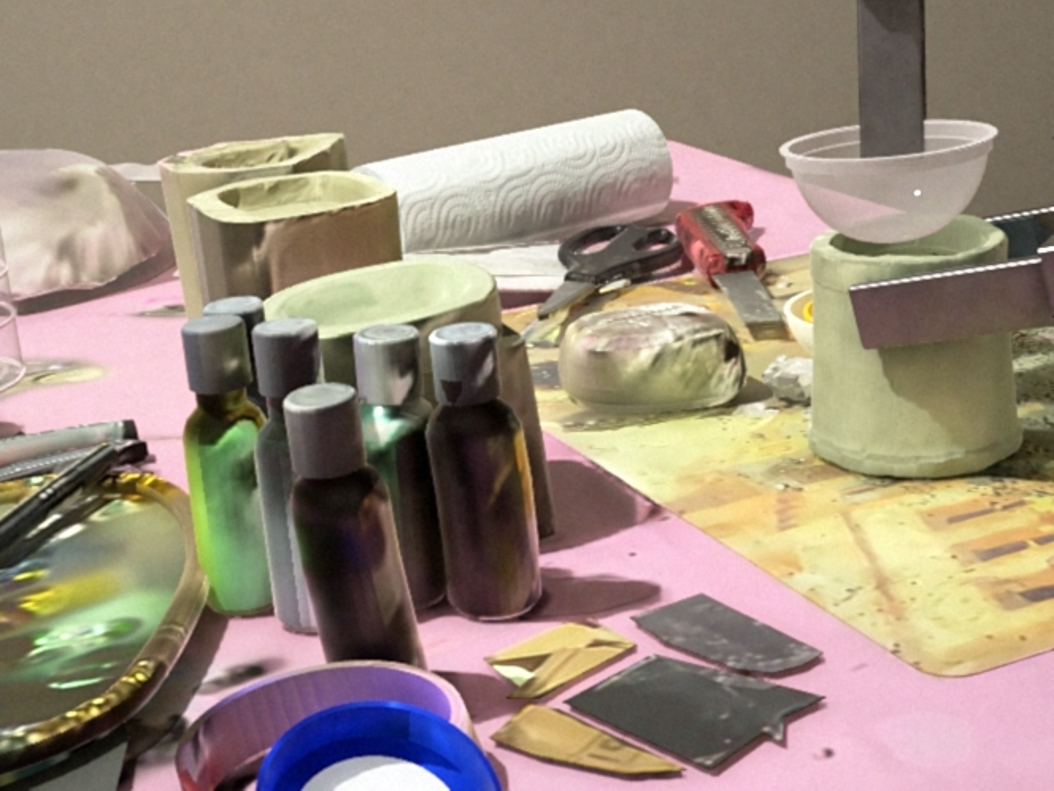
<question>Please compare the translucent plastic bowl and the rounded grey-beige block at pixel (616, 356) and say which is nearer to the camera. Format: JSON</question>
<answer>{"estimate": "translucent plastic bowl"}</answer>
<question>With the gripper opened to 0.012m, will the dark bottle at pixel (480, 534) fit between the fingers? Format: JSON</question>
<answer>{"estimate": false}</answer>
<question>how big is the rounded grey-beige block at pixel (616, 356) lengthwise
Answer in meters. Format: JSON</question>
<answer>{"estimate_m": 0.076}</answer>
